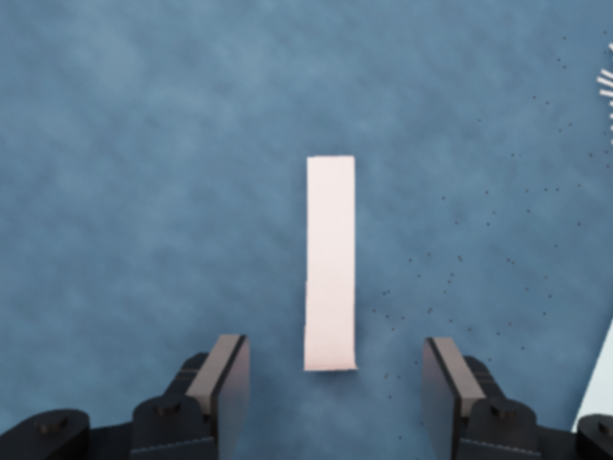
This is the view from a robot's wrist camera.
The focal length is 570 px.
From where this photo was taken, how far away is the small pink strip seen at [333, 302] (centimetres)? 17.9
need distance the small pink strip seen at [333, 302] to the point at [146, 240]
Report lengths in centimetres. 6.3
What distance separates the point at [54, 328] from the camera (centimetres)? 18.4
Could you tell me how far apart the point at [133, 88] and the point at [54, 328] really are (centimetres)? 7.9
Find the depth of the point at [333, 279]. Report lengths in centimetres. 18.0
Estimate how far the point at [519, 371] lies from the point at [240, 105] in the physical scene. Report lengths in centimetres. 12.4
